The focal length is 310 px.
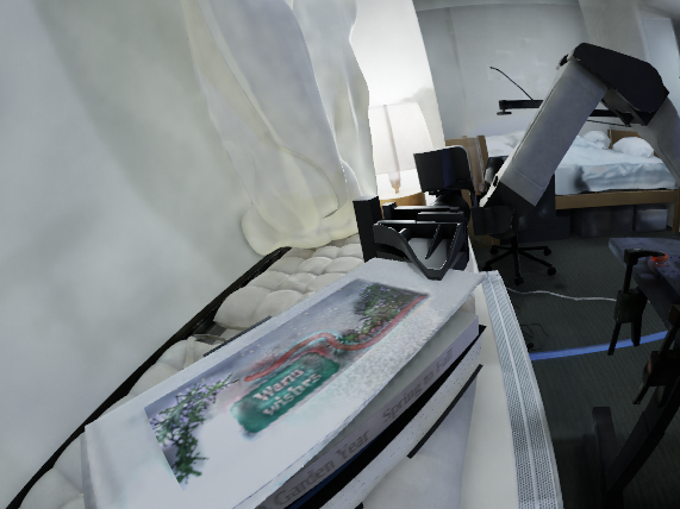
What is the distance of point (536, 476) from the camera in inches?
12.51

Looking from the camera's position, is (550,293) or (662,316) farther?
(550,293)

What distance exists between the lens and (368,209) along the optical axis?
0.39 m

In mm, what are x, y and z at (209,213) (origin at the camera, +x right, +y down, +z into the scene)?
(-242, -77, 544)

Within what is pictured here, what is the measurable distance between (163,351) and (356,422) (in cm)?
38.0

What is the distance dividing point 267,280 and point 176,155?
0.28 metres

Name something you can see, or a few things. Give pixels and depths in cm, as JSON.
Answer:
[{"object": "office chair", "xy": [519, 278], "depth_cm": 178.2}, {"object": "white rectangular box", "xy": [292, 366], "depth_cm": 18.2}]

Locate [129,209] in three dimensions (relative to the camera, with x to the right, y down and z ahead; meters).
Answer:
(-0.301, -0.066, 0.376)

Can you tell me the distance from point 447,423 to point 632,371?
1401mm

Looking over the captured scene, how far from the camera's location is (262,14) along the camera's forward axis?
30.1cm

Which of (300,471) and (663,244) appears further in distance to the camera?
(663,244)

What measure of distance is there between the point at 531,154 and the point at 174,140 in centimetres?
53.5

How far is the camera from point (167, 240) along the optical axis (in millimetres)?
444

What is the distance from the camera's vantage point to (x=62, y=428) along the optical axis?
223mm

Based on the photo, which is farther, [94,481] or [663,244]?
[663,244]

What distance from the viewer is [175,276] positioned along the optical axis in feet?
1.49

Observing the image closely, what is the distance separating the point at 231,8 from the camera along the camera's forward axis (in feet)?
0.92

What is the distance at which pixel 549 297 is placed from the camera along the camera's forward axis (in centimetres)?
157.8
